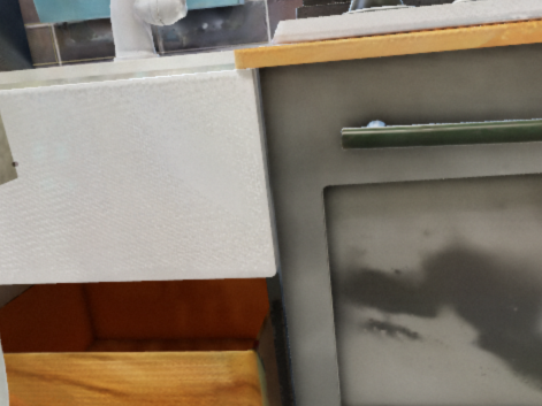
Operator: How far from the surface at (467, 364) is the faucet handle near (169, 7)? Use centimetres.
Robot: Around 43.1 centimeters
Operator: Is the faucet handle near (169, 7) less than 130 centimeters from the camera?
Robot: Yes
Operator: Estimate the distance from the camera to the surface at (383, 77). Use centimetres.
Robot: Around 35.8 centimeters
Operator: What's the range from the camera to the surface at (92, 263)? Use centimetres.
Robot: Around 42.2 centimeters
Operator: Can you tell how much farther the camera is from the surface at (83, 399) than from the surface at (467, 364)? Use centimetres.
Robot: Around 6.6 centimeters
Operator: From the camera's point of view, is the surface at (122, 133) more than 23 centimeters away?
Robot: Yes
